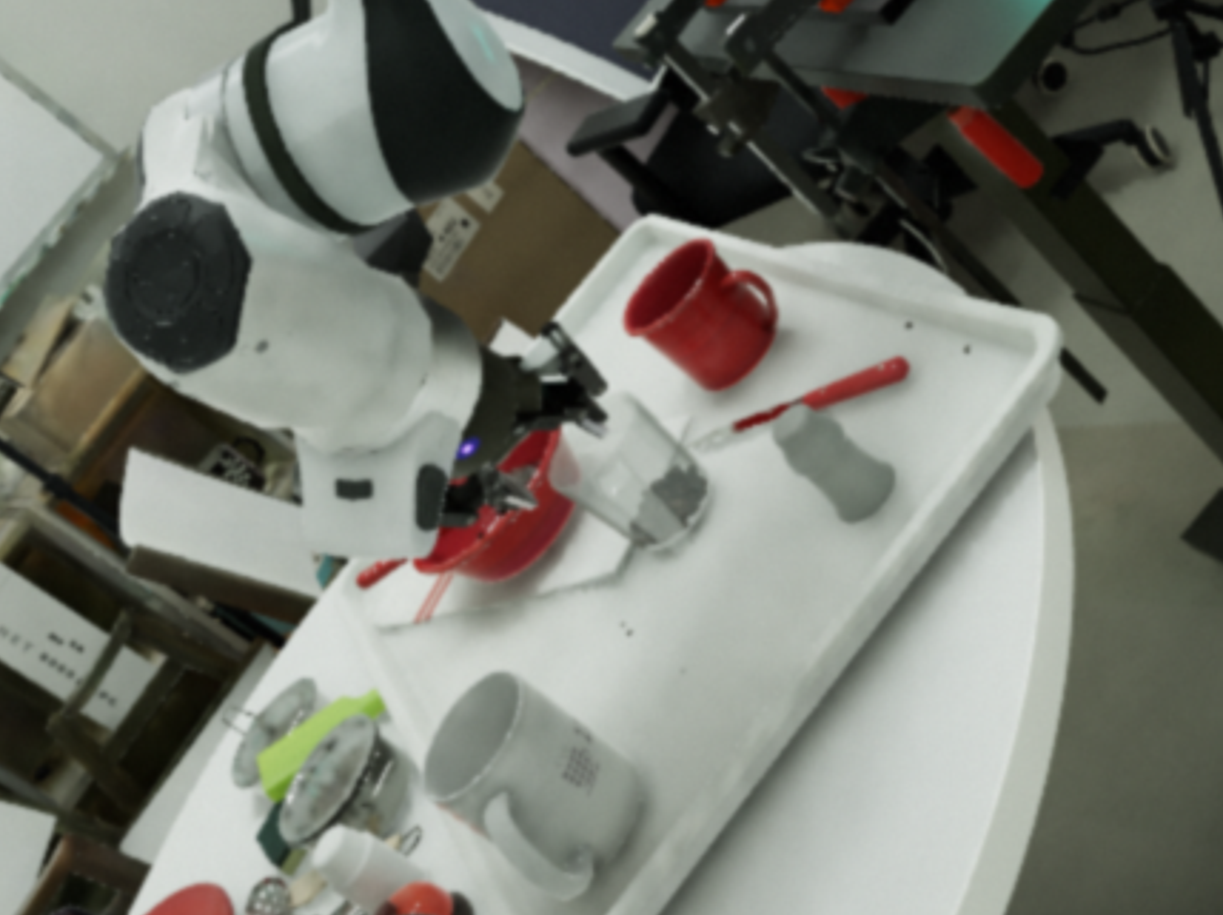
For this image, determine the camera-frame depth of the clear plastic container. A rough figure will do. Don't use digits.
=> Ninety-three centimetres
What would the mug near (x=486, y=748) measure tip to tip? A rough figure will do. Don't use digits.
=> Twelve centimetres
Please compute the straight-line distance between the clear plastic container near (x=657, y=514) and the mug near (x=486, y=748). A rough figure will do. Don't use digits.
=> Eighteen centimetres
